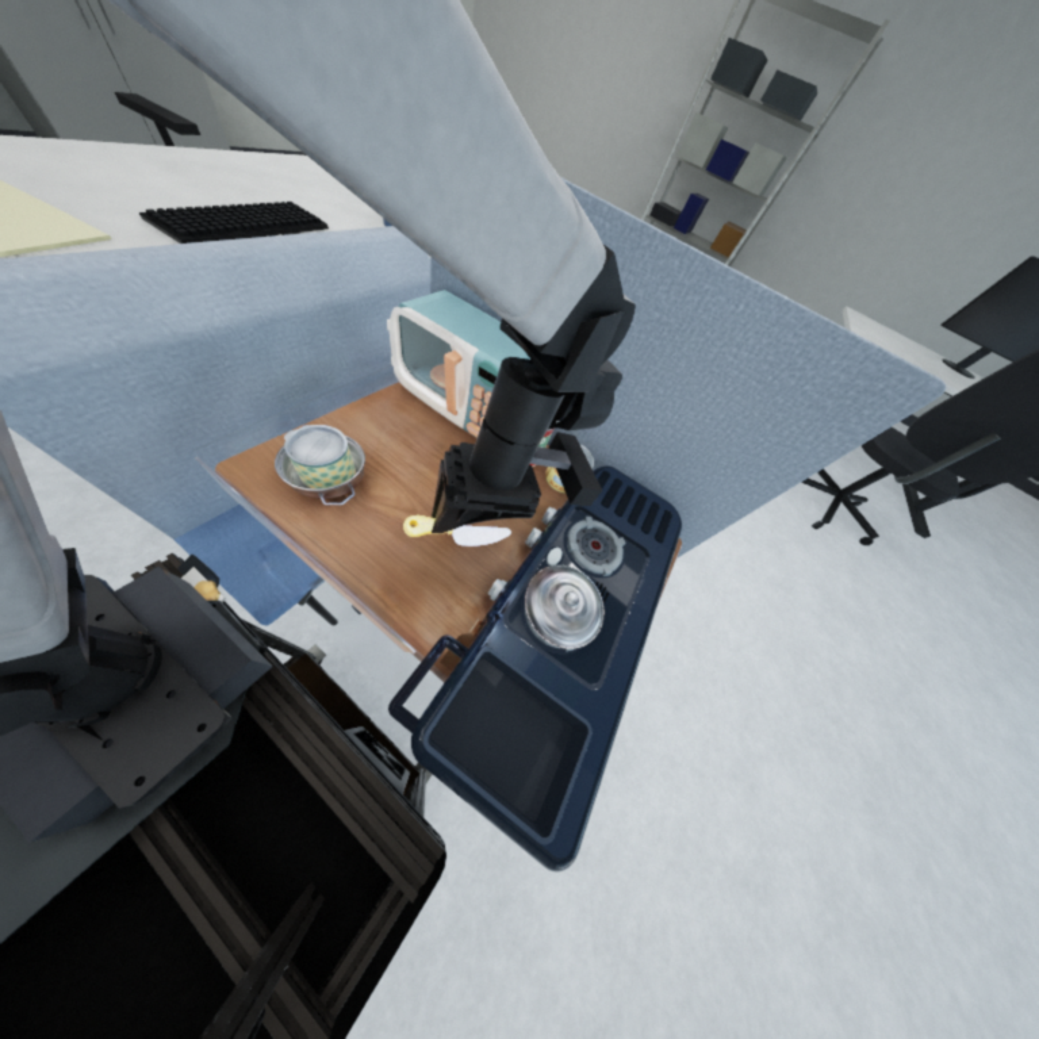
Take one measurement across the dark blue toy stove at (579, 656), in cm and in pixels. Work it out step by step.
True size ≈ 42.6 cm
Edges: (466, 802), (681, 525)
Size in pixels = sqrt((681 - 466)^2 + (802 - 525)^2) = 351 px
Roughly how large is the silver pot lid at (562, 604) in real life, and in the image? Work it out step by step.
True size ≈ 9.3 cm
Edges: (534, 576), (595, 637)
Size in pixels = sqrt((595 - 534)^2 + (637 - 576)^2) = 86 px
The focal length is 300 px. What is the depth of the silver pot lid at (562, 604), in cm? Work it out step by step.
Distance from the camera = focal length * true size / size in pixels = 300 * 9.3 / 86 = 32.4 cm
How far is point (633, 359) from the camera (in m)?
0.399
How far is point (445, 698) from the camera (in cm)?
27.7
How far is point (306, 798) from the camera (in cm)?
31.3
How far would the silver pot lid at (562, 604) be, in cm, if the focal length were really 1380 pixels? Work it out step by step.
Distance from the camera = focal length * true size / size in pixels = 1380 * 9.3 / 86 = 149.2 cm
